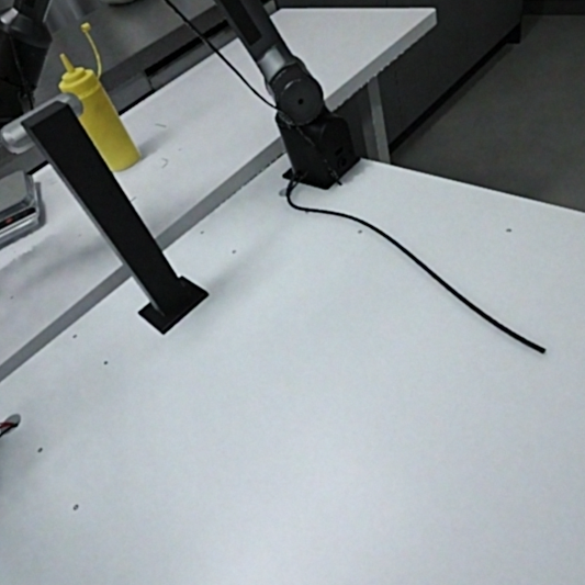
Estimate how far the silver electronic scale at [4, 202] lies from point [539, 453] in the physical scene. 0.897 m
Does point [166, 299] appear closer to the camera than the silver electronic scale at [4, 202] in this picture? yep
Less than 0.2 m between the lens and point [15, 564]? nope
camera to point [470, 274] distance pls 0.498 m
